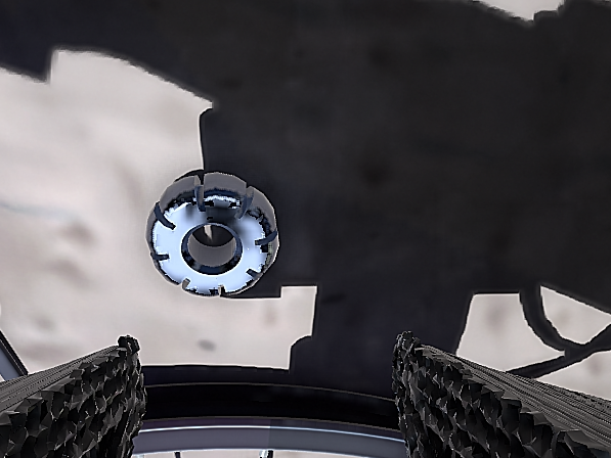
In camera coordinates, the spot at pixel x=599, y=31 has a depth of 17.4 cm.
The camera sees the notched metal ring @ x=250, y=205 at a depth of 17.5 cm.
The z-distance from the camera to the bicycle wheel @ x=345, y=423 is 20.9 cm.
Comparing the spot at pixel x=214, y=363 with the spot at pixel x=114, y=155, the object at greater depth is the spot at pixel x=214, y=363.
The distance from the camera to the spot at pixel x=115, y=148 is 17.8 cm.
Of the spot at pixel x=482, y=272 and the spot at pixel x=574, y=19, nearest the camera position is the spot at pixel x=574, y=19.
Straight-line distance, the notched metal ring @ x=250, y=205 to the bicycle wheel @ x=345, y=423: 8.5 cm.
